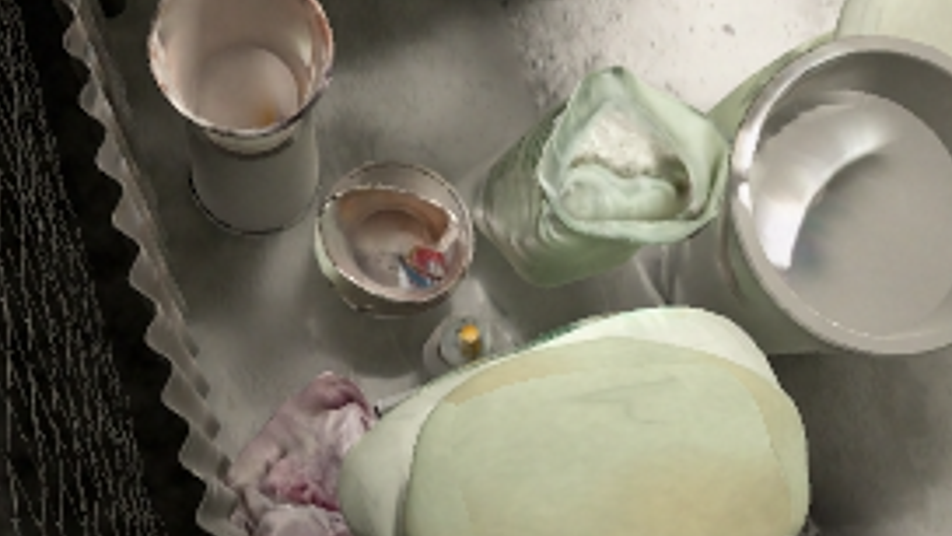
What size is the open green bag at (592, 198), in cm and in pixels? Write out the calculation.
Real size: about 43.9 cm
Edges: (516, 269), (692, 107)
Size in the image = sqrt((692 - 516)^2 + (269 - 107)^2) = 239 px
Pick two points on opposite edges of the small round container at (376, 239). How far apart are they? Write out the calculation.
Real size: about 26.8 cm
Edges: (326, 207), (458, 274)
Size in the image = sqrt((458 - 326)^2 + (274 - 207)^2) = 148 px
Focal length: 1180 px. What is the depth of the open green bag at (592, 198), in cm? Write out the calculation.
Distance from the camera = focal length * real size / size in the image = 1180 * 43.9 / 239 = 216.7 cm
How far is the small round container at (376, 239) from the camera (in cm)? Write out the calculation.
Distance from the camera = focal length * real size / size in the image = 1180 * 26.8 / 148 = 213.7 cm
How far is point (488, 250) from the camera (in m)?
2.470
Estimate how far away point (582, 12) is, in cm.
254.4
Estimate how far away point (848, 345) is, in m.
1.886
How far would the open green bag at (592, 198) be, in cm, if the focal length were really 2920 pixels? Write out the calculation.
Distance from the camera = focal length * real size / size in the image = 2920 * 43.9 / 239 = 536.4 cm
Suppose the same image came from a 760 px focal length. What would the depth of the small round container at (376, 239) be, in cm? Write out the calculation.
Distance from the camera = focal length * real size / size in the image = 760 * 26.8 / 148 = 137.6 cm
